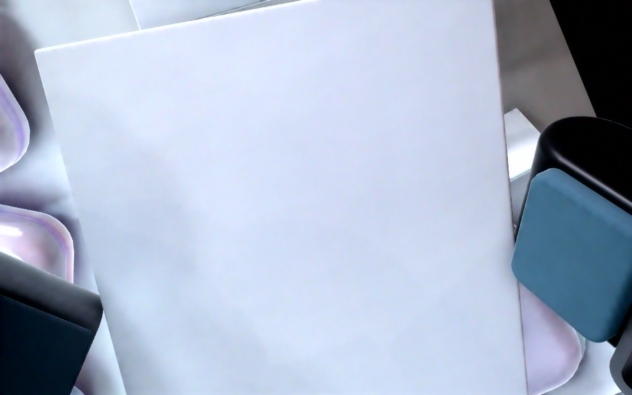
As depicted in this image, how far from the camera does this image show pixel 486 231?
0.101 metres

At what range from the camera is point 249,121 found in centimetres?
10.3

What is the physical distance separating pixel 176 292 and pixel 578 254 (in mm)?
70

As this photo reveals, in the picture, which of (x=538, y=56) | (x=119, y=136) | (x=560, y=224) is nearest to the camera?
(x=560, y=224)

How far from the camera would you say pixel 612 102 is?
0.526 metres

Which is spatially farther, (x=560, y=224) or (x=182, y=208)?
(x=182, y=208)

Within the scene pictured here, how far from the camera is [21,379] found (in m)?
0.103

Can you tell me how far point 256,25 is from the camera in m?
0.098

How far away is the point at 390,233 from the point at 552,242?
0.089 feet

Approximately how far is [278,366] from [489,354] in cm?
3.9

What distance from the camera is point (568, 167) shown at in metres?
0.084

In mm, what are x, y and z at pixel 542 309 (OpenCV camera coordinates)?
(66, 33, 176)

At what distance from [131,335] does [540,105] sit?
13.8cm

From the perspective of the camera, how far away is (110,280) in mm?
115

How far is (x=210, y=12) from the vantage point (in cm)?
14.0

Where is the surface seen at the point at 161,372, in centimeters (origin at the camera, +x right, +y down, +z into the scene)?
(-3.0, 3.4, 11.9)

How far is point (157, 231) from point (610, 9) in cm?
50.0

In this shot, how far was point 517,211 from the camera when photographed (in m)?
0.175

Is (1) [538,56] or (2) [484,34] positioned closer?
(2) [484,34]

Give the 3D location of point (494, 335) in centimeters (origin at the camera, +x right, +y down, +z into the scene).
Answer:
(3.1, 2.4, 10.6)

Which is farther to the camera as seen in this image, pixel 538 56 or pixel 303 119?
pixel 538 56

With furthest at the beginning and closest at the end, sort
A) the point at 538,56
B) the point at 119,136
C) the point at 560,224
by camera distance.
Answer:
the point at 538,56, the point at 119,136, the point at 560,224
